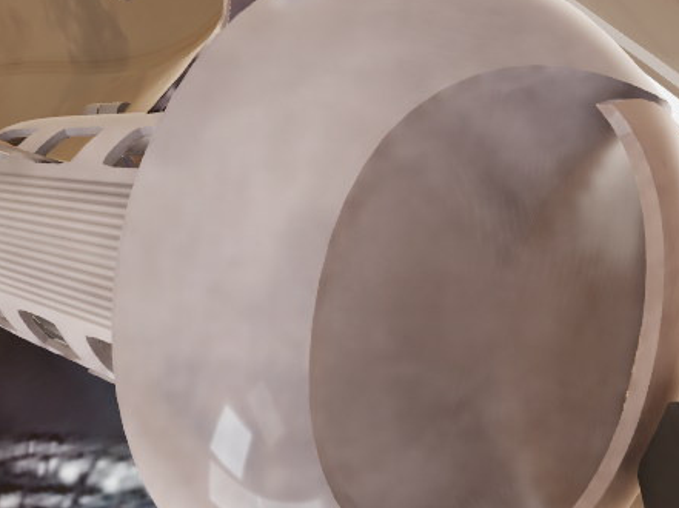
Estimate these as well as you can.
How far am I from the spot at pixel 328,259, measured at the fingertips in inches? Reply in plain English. 1.0 inches.
